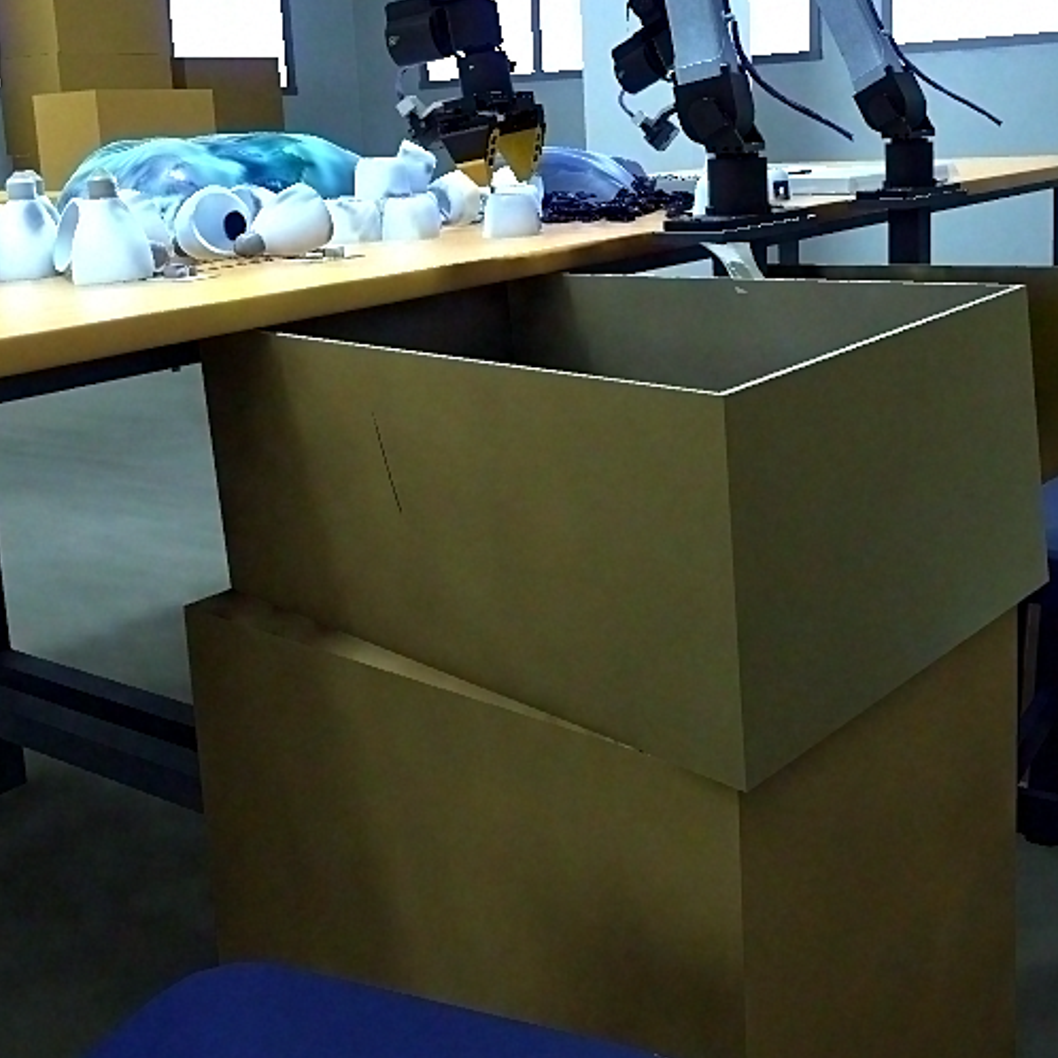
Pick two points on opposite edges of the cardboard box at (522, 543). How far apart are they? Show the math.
Actual size ~ 66.0 cm
Endpoints: (229, 583), (1040, 475)
Apparent size = sqrt((1040 - 229)**2 + (583 - 475)**2) = 818 px
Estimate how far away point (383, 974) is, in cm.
104.0
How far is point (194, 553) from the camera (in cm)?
285.7
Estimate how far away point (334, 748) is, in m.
1.03
